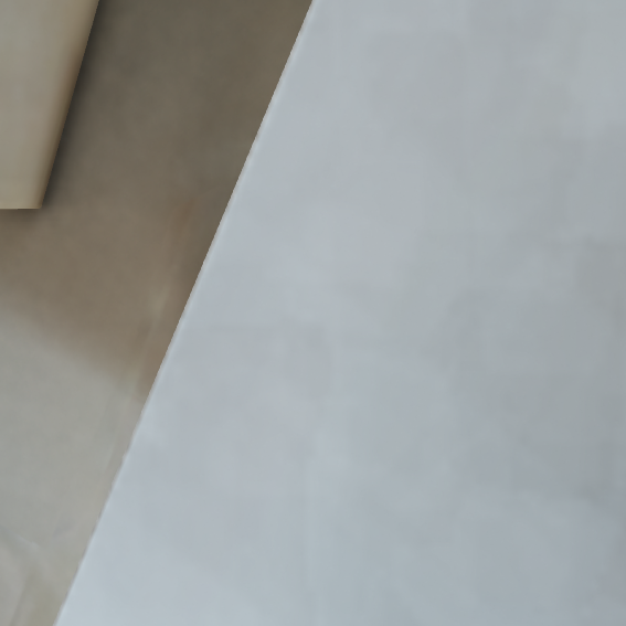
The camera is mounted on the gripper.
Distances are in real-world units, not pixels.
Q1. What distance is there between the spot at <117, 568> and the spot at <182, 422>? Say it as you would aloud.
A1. Four centimetres

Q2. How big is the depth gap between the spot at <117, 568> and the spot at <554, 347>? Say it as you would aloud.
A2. Three centimetres

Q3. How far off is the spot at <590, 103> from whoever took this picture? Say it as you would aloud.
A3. Twenty centimetres

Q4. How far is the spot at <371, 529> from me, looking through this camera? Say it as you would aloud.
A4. Twenty-two centimetres

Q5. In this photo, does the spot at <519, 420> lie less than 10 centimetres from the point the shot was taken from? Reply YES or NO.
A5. NO

